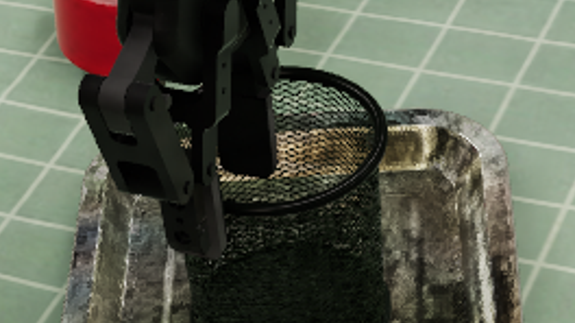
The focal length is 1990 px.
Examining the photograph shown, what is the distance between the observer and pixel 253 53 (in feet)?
2.357

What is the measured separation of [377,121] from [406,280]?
9.7 centimetres

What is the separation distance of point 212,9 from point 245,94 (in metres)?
0.079

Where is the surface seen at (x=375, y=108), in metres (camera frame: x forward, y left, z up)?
(0.779, -0.034, 0.021)

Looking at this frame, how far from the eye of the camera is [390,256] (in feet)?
2.808

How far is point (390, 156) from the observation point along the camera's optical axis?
90.3cm

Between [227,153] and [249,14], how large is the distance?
77 mm

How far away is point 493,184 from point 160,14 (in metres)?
0.260

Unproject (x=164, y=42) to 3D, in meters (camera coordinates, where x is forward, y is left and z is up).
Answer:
(0.649, 0.040, 0.039)

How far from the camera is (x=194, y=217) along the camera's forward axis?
0.704 meters

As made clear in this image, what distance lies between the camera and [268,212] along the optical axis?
0.738 metres

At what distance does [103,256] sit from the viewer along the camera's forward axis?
0.854 m

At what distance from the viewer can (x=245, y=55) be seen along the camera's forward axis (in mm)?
735

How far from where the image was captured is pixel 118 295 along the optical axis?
848mm

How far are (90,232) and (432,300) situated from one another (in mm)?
151

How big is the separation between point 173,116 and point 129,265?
19.4cm

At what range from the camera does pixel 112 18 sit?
0.959 m

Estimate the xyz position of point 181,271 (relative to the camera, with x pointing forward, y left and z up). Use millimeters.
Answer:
(859, 46, -48)
